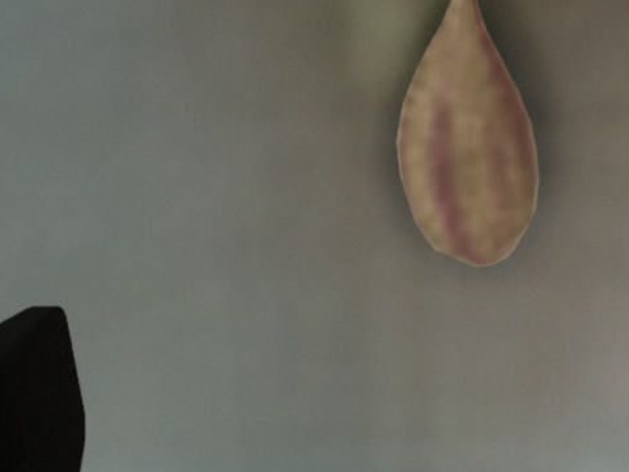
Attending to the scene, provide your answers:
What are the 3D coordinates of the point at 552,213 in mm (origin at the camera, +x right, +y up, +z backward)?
(30, 3, -179)

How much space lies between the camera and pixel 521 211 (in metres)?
0.166

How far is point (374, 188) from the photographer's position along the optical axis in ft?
0.590

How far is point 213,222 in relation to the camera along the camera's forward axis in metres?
0.185

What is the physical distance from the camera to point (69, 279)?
19.0 centimetres

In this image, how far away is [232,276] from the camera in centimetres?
18.9

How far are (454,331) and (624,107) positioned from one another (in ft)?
0.134

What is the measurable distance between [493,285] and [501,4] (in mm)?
41

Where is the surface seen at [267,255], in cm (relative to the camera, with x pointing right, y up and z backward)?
(-0.6, -0.3, -18.7)

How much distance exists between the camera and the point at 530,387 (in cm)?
19.5

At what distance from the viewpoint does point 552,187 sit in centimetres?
17.6

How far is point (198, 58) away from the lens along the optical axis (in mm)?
172

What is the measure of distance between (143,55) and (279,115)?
0.018 meters

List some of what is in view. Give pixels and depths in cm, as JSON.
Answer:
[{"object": "garlic clove", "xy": [479, 158], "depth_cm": 15.9}]
